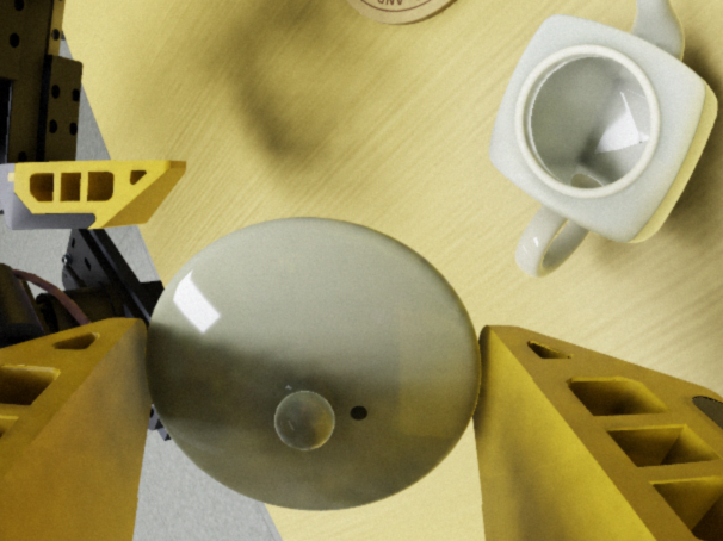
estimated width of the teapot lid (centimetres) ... 5.1
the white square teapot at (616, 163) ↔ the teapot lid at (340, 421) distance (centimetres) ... 18.5
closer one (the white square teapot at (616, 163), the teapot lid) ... teapot lid
